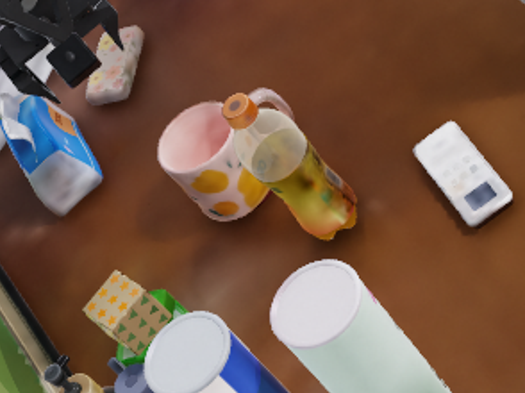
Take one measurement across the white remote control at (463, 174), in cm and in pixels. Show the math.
Real size ≈ 5.3 cm
Edges: (443, 191), (484, 159)
Size in the image = √((484 − 443)² + (191 − 159)²) = 52 px
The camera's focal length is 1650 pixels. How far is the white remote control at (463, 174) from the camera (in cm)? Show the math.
Distance from the camera = focal length × real size ÷ size in the image = 1650 × 5.3 ÷ 52 = 168.2 cm
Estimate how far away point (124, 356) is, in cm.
169.8
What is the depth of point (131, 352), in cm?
169.6
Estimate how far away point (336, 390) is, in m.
1.18
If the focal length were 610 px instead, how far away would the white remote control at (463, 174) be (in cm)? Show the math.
Distance from the camera = focal length × real size ÷ size in the image = 610 × 5.3 ÷ 52 = 62.2 cm
